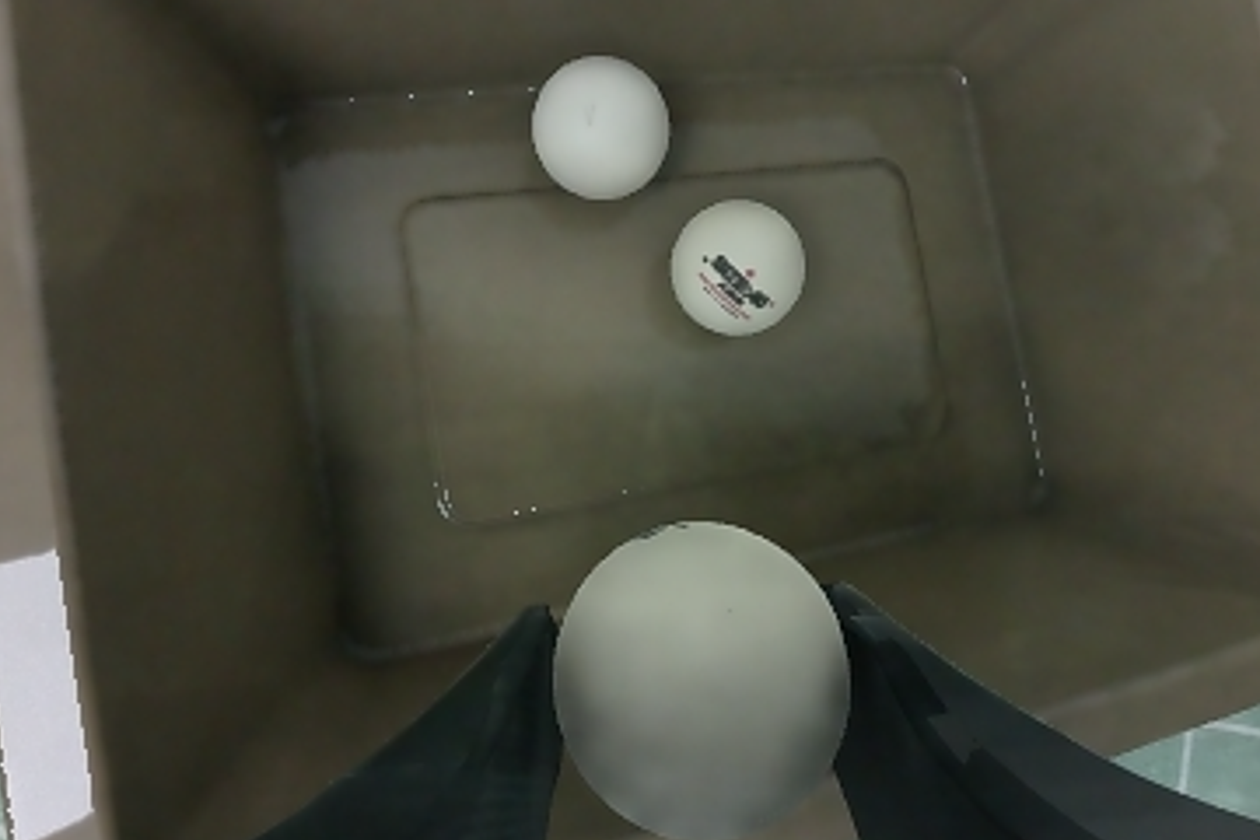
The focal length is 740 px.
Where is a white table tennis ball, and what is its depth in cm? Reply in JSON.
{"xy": [666, 729], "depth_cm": 8.2}
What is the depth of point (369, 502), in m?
0.213
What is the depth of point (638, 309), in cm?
23.6
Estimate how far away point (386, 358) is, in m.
0.218
